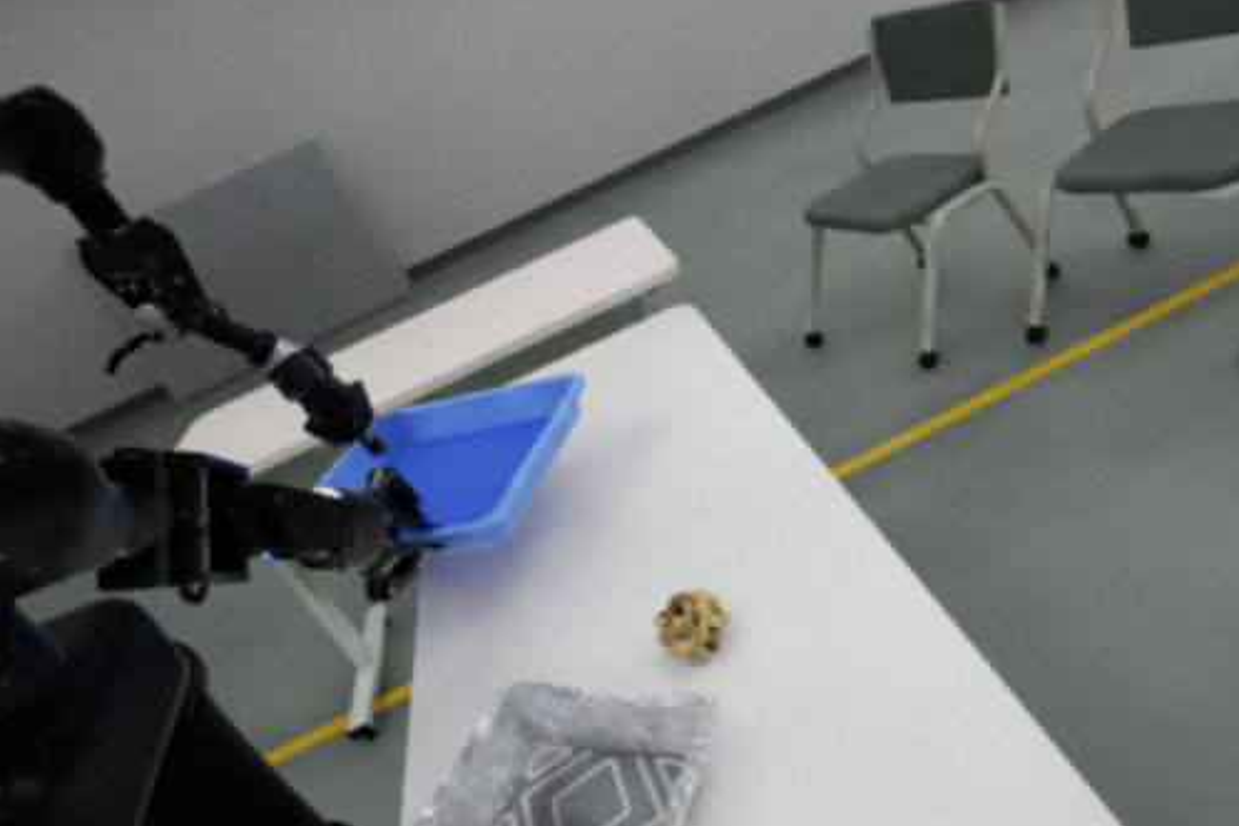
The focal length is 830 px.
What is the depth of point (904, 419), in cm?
228.8
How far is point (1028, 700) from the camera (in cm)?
145.4
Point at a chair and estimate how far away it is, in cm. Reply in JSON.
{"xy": [1200, 140], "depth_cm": 195.2}
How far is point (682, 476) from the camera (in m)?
1.014
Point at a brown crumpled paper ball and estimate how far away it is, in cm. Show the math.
Location: (685, 628)
Edges: (659, 631), (728, 614)
Span in pixels = sqrt((728 - 659)**2 + (631 - 614)**2) = 71 px
True span ~ 6.5 cm
Distance from the camera = focal length * true span / span in pixels = 830 * 6.5 / 71 = 76.0 cm
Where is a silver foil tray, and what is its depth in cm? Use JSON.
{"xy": [558, 742], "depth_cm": 73.1}
